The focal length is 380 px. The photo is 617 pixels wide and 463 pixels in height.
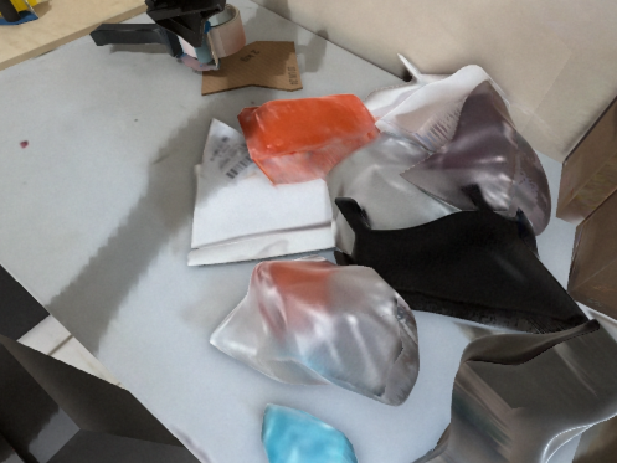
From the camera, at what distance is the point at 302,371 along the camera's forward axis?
1.194ft

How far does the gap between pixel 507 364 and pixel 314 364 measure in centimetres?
15.6

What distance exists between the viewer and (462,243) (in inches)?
16.26

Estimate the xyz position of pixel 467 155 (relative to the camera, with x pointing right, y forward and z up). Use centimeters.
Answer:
(19.8, 44.4, 9.4)

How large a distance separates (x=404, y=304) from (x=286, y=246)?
16.0 cm

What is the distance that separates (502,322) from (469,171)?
0.581ft

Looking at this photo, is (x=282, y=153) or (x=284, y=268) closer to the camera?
(x=284, y=268)

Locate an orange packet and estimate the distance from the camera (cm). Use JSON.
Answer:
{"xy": [282, 124], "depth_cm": 49.9}

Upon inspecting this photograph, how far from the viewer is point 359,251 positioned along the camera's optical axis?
428 mm

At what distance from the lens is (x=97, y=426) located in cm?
41.5

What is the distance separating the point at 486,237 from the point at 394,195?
0.380 feet

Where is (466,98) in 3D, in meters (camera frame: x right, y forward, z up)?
(0.215, 0.479, 0.180)

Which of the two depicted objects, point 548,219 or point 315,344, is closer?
point 315,344

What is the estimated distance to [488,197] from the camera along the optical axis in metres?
0.424

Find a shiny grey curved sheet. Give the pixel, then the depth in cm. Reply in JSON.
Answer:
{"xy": [570, 379], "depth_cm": 26.5}

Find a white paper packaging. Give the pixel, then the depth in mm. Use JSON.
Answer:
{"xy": [231, 233], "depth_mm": 467}

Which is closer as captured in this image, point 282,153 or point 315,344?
point 315,344

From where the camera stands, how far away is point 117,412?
525 millimetres

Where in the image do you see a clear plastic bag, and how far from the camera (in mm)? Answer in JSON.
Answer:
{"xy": [376, 334], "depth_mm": 338}

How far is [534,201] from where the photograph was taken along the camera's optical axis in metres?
0.430

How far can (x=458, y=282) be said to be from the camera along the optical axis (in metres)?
0.411
